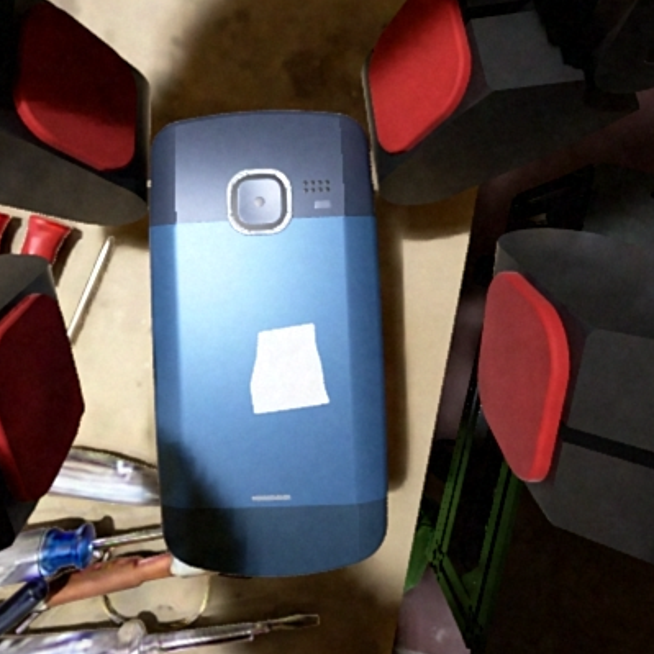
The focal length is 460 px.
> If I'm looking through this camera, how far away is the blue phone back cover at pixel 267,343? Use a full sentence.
In this image, the depth of the blue phone back cover at pixel 267,343 is roughly 11.3 centimetres.
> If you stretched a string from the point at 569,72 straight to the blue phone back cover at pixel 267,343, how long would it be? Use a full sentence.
The point at 569,72 and the blue phone back cover at pixel 267,343 are 8.3 centimetres apart.
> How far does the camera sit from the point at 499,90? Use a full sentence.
Along the camera's viewing axis, the point at 499,90 is 8.5 centimetres out.
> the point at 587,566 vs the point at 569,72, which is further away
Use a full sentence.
Of the point at 587,566 and the point at 569,72, the one farther from the camera is the point at 587,566.
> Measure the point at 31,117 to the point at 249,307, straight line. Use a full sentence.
In the real scene, the point at 31,117 and the point at 249,307 are separated by 6.1 centimetres, point to point.
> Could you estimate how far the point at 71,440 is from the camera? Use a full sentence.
From the viewpoint of this photo, the point at 71,440 is 9.7 centimetres away.
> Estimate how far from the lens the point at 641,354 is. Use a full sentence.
Along the camera's viewing axis, the point at 641,354 is 6.8 centimetres out.
